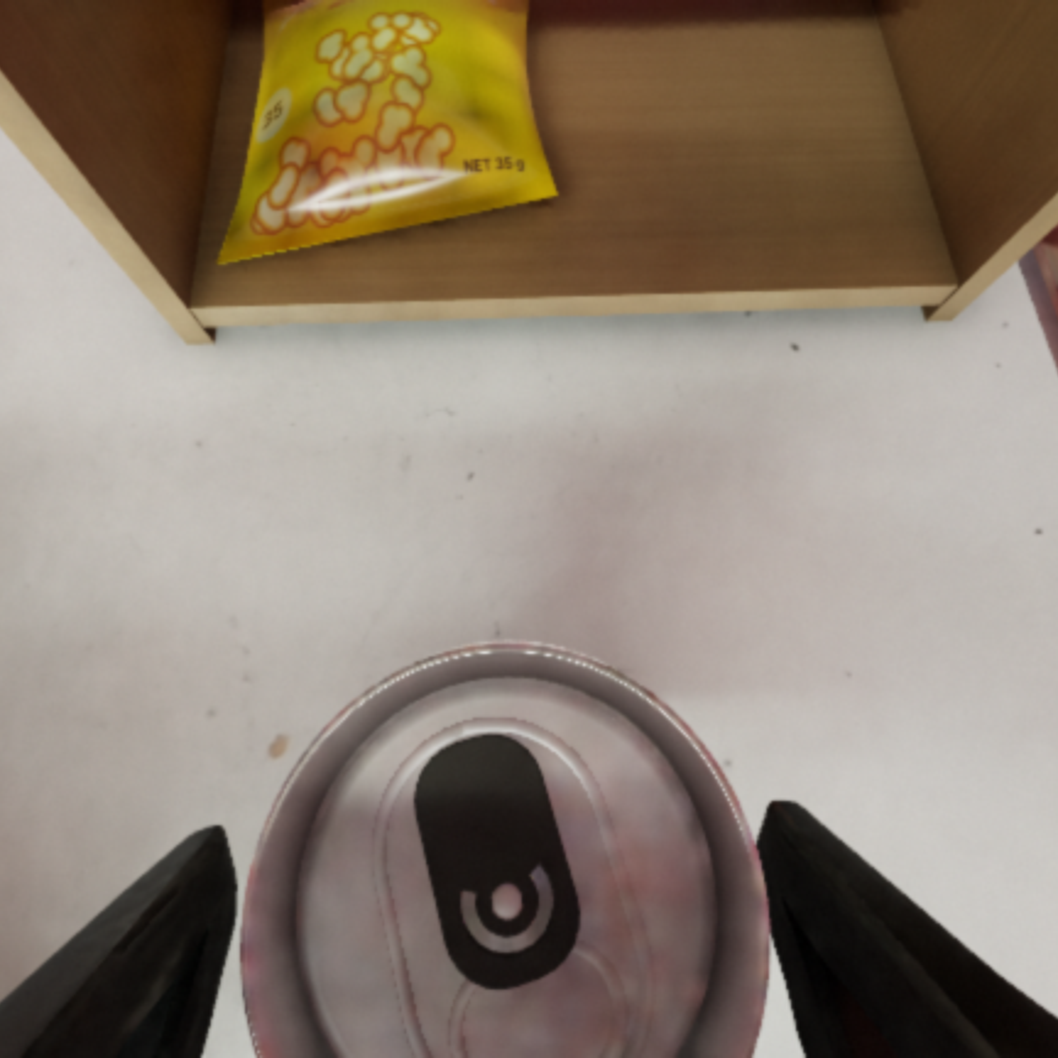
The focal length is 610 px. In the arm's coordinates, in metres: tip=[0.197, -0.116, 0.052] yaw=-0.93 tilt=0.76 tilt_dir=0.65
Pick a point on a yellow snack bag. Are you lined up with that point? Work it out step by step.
Yellow snack bag: at (395, 128)
Where the gripper would land, going straight down: (505, 780)
Error right in the picture ≈ -0.033 m
Error up in the picture ≈ 0.225 m
Picture right, in the arm's axes = (cos(yaw), sin(yaw)) = (cos(-0.93), sin(-0.93)) = (0.598, -0.802)
Picture up, in the arm's axes = (-sin(yaw), cos(yaw)) = (0.802, 0.598)
Move = error right × picture right + error up × picture up = -0.033 × (0.598, -0.802) + 0.225 × (0.802, 0.598) = (0.161, 0.161) m
New position = tip + move = (0.197, -0.116) + (0.161, 0.161) = (0.358, 0.045) m
Distance to move = √(0.161² + 0.161²) = 0.228 m
Lined up (within 0.02 m)? 0.228 ≥ 0.02, so no
